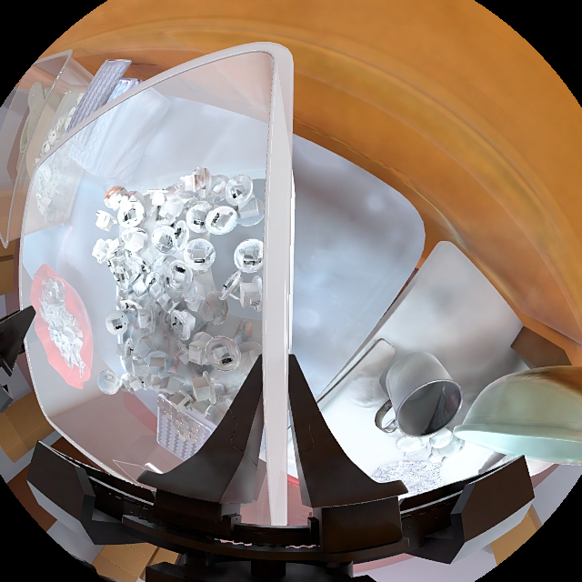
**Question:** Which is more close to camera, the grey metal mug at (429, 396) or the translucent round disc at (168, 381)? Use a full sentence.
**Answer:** Depth-wise, of the grey metal mug at (429, 396) and the translucent round disc at (168, 381), the nearer is the translucent round disc.

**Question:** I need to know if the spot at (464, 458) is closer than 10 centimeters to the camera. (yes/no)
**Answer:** no

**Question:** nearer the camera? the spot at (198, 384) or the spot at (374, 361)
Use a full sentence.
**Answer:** Checking the spot at (198, 384) against the spot at (374, 361), the one with less depth is the spot at (198, 384).

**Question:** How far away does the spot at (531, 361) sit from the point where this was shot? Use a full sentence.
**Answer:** The distance between the lens and the spot at (531, 361) is 20.2 centimeters.

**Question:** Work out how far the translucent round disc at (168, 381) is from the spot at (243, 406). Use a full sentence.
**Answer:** From the translucent round disc at (168, 381) to the spot at (243, 406) it is 17.0 centimeters.

